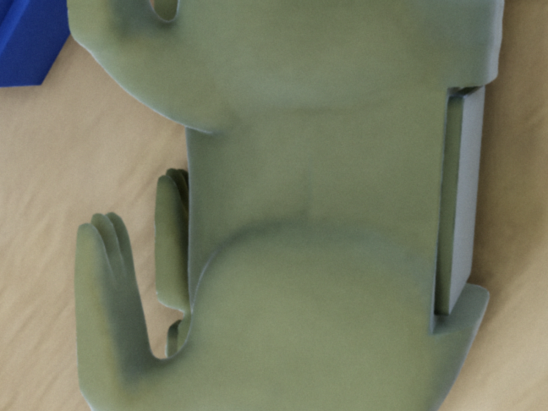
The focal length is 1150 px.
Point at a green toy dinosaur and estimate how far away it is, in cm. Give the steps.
Location: (370, 204)
Edges: (76, 333), (476, 333)
Apparent size = 476 - 76 = 400 px
True size ≈ 5.7 cm
Depth = focal length × true size / apparent size = 1150 × 5.7 / 400 = 16.4 cm
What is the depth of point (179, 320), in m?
0.207
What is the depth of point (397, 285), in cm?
15.3
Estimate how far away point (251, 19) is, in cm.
15.0
